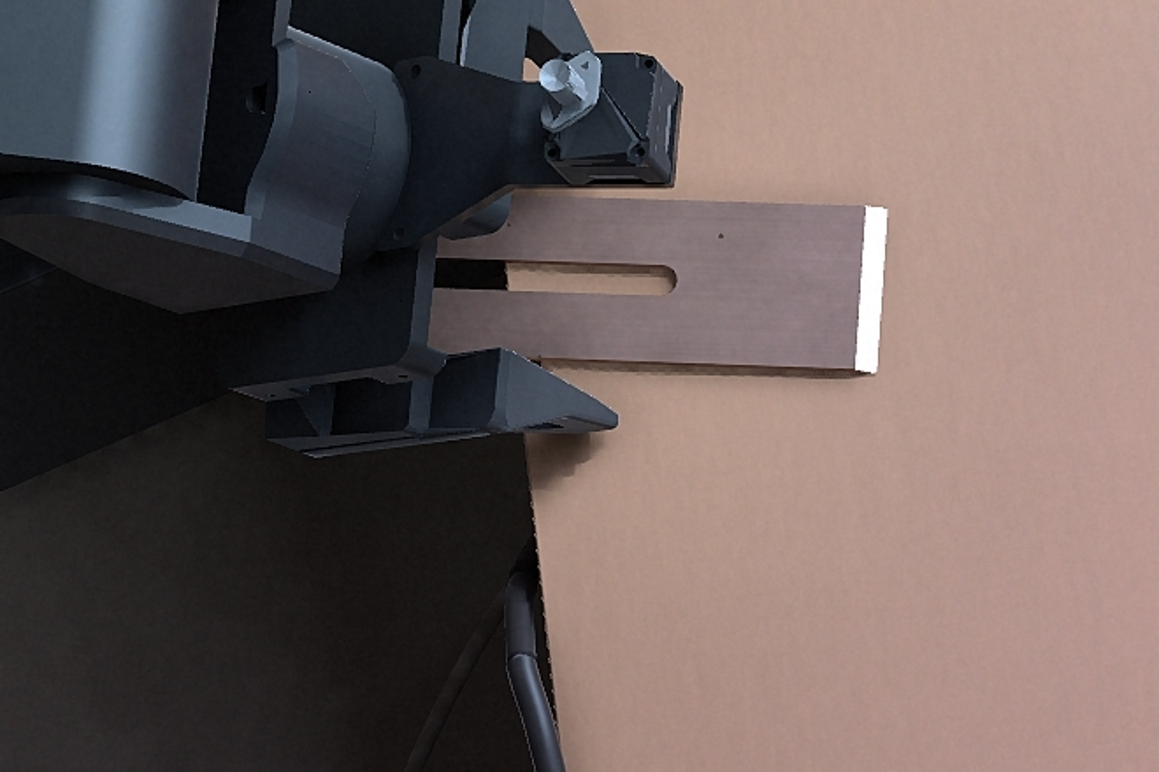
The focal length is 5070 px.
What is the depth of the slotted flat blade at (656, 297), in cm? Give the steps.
Real span ≈ 4.3 cm
Edge pixels: (654, 364), (659, 200)
Span in the image = √((659 − 654)² + (364 − 200)²) = 164 px
Depth = focal length × real span ÷ span in the image = 5070 × 4.3 ÷ 164 = 132.9 cm
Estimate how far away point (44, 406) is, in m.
2.027
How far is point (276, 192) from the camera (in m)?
1.156
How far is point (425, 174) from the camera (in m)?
1.185
